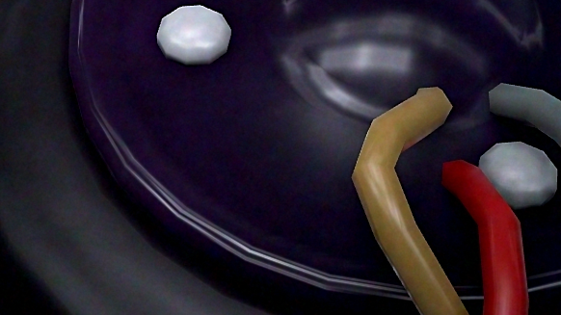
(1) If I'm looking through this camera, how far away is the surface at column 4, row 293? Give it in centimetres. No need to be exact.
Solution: 7 centimetres
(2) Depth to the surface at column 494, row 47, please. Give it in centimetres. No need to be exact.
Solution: 8 centimetres
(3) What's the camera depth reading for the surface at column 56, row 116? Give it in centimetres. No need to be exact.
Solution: 8 centimetres
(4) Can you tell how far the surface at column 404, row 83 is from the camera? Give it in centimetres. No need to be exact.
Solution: 8 centimetres
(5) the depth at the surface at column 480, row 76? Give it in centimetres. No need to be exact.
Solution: 8 centimetres
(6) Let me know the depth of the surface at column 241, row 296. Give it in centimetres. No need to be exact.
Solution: 7 centimetres
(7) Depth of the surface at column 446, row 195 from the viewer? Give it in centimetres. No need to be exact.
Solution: 7 centimetres
